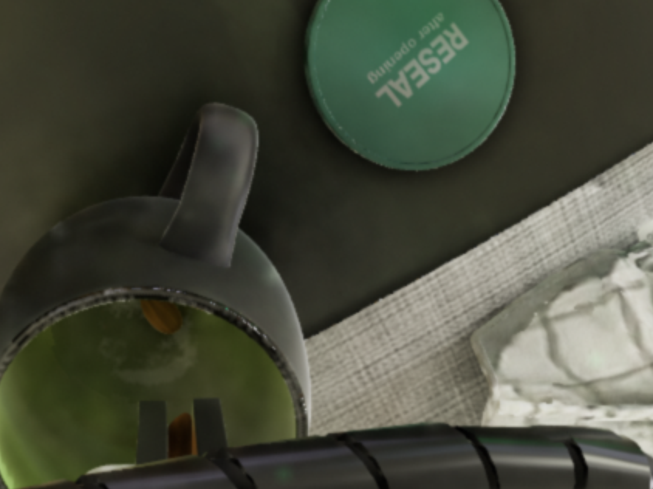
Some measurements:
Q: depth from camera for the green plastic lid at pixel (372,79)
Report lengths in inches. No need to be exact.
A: Roughly 10 inches.
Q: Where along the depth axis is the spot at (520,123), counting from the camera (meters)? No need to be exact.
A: Roughly 0.29 meters.
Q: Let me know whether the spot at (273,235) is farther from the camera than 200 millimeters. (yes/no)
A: Yes.
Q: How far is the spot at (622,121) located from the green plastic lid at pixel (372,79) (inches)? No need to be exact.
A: Roughly 5 inches.
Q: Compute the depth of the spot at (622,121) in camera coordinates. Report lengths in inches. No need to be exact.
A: Roughly 12 inches.
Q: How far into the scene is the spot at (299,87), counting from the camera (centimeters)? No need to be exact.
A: Roughly 27 centimeters.
